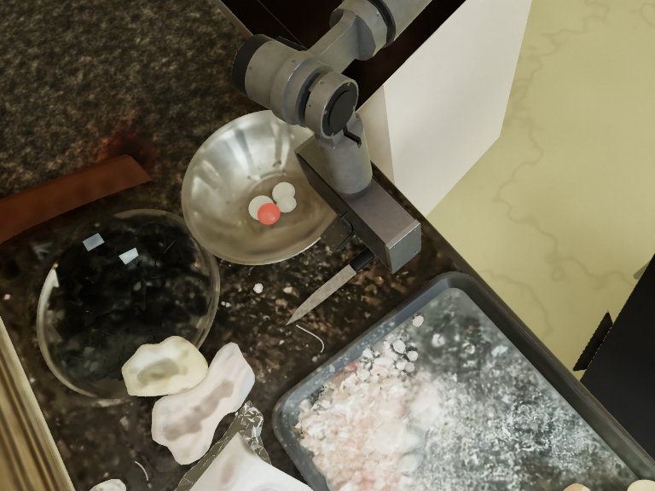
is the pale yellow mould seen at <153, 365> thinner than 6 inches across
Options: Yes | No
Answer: Yes
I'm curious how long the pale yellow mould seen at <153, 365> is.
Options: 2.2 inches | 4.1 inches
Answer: 4.1 inches
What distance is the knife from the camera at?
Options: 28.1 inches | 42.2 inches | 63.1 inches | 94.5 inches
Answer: 28.1 inches
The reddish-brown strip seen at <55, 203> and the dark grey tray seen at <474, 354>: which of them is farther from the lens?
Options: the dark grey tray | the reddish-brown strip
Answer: the reddish-brown strip
